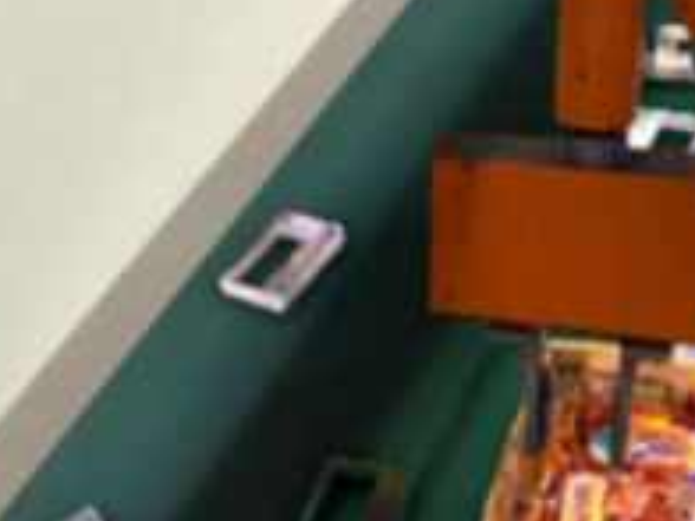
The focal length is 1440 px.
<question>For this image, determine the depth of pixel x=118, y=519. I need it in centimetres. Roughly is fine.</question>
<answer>96</answer>
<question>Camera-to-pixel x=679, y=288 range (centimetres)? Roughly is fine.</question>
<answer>72</answer>
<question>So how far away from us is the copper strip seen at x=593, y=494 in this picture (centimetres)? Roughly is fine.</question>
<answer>84</answer>
